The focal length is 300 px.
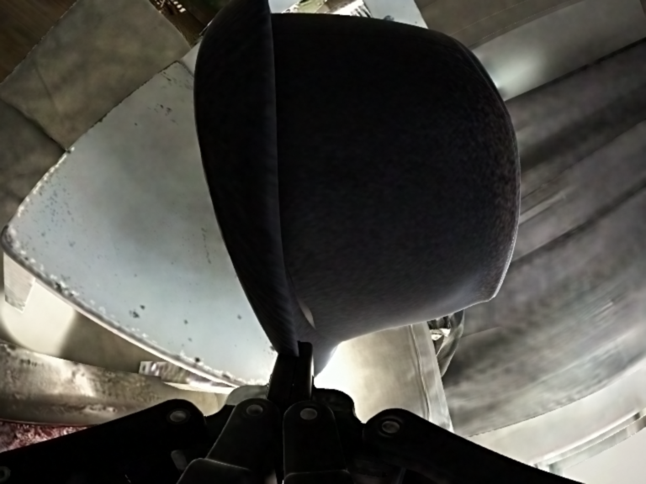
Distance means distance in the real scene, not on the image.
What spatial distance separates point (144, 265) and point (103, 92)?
15.78 inches

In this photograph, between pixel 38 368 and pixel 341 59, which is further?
pixel 38 368

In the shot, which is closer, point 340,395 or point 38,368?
point 340,395

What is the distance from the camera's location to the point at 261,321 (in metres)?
0.09

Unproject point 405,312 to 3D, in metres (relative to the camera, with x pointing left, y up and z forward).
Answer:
(-0.035, -0.030, 0.123)

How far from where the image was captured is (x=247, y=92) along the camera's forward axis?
6.1 centimetres

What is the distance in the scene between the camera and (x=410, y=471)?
6.1 centimetres

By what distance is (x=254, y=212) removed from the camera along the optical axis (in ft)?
0.22

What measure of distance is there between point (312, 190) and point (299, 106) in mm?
22

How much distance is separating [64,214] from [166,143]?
117 mm

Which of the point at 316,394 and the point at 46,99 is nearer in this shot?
the point at 316,394

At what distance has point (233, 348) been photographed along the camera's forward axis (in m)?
0.23

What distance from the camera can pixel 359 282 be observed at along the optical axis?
0.324 feet

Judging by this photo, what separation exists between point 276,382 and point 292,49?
0.10m

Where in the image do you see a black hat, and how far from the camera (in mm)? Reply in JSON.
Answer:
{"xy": [381, 128], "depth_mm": 75}

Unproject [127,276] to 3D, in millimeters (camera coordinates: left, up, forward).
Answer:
(132, -24, 172)

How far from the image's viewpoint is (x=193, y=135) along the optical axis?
0.862 feet

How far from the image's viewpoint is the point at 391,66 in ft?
0.25
